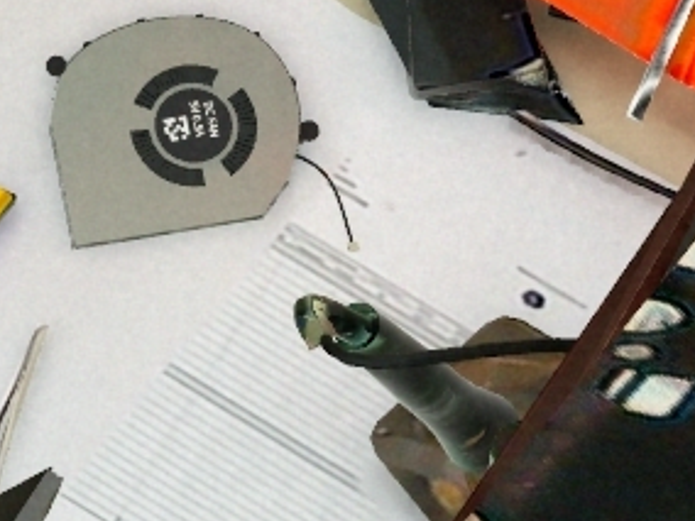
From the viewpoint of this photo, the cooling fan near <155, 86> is 1.89 m away.
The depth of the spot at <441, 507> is 1.82 m.
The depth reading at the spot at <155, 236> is 1.87 m.
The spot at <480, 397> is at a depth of 1.75 m.
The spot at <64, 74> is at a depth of 1.88 m.
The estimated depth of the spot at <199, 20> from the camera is 1.89 m.
